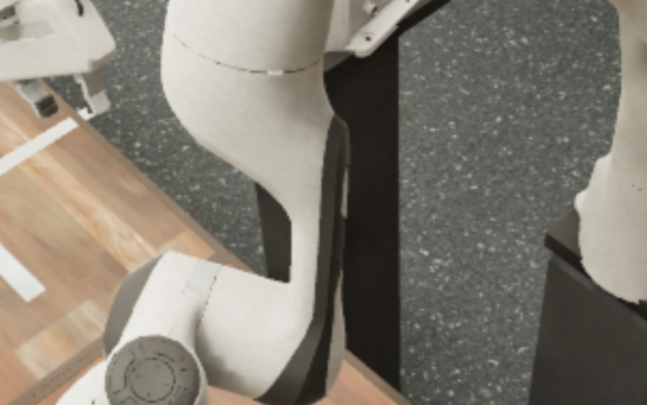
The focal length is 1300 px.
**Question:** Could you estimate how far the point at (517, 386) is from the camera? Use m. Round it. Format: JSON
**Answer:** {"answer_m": 2.2}

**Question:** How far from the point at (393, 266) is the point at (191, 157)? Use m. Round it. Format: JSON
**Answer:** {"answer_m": 0.8}

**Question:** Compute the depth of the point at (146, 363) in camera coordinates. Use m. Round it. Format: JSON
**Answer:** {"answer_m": 0.9}

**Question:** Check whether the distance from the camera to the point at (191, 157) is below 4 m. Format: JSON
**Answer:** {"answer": true}

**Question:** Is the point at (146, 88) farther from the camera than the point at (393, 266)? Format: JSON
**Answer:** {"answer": true}

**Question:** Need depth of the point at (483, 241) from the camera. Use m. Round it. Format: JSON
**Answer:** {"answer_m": 2.4}

